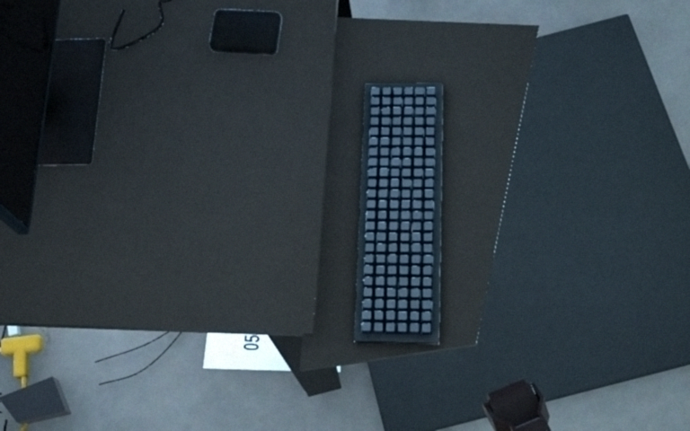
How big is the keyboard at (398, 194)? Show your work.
Real span ≈ 45.5 cm
Edges: (396, 343), (401, 83)
Span in pixels = √((401 - 396)² + (343 - 83)²) = 260 px
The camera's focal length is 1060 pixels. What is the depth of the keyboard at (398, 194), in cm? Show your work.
Depth = focal length × real span / span in pixels = 1060 × 45.5 / 260 = 185.5 cm
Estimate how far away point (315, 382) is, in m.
2.439
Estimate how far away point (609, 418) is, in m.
2.511
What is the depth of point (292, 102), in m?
1.801
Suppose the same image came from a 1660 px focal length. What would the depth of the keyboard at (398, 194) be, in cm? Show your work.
Depth = focal length × real span / span in pixels = 1660 × 45.5 / 260 = 290.5 cm
